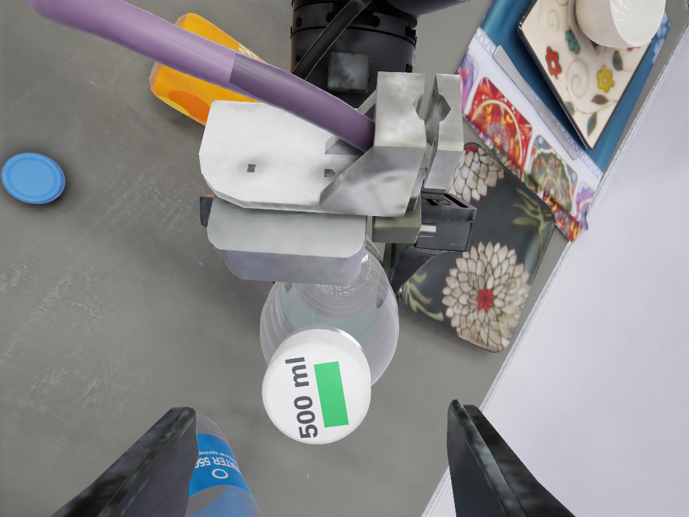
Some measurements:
The z-distance from the camera to the silver knife located at (548,119) is 51.9 centimetres.
The z-distance from the camera to point (101,97) is 28.9 centimetres.
The z-distance from the camera to point (579,149) is 56.4 centimetres.
The z-distance from the camera to point (200,478) is 26.0 centimetres.
The z-distance from the camera to the blue bottle cap located at (39,174) is 26.8 centimetres.
